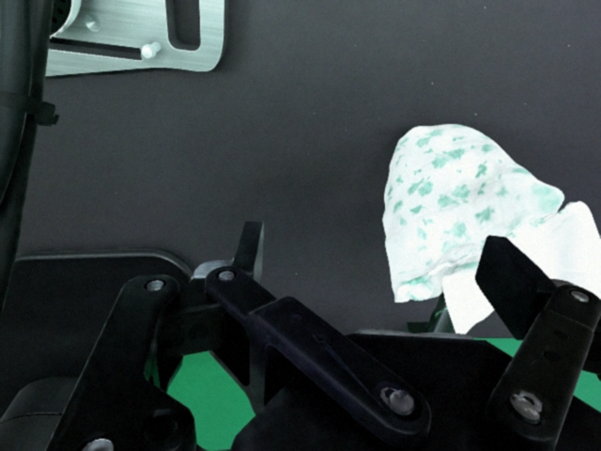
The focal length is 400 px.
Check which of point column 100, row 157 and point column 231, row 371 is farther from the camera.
Point column 100, row 157

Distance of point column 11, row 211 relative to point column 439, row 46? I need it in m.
Approx. 0.366 m

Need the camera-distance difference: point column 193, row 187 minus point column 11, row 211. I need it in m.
Approx. 0.368 m

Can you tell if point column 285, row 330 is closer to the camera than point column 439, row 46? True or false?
True

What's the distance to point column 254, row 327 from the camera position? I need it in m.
Approx. 0.093 m

